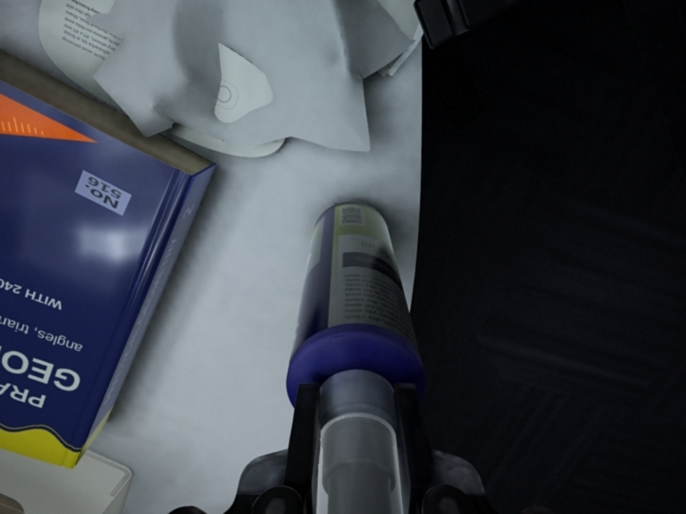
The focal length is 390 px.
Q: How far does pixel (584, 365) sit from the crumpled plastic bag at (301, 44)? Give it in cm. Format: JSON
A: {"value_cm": 135.0}
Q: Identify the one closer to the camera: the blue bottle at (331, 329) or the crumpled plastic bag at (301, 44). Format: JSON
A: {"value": "blue bottle"}
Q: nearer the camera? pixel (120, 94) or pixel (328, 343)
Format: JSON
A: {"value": "pixel (328, 343)"}
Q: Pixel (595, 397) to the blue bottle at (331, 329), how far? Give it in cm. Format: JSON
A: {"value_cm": 146.5}
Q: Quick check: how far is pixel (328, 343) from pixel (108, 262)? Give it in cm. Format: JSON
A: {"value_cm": 16.2}
